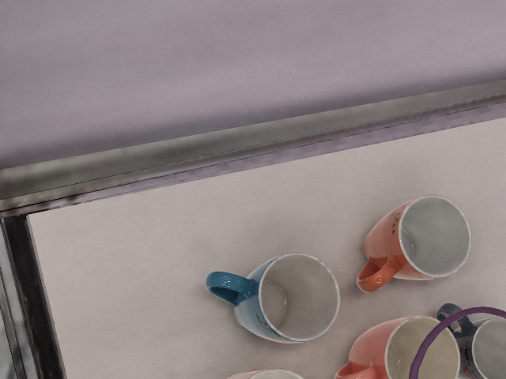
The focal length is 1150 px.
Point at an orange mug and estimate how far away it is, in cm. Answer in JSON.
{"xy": [401, 248], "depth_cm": 110.2}
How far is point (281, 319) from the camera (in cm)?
114.3
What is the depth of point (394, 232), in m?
1.112
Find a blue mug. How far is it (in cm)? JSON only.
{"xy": [281, 313], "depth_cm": 114.4}
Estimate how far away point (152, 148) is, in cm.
119.7
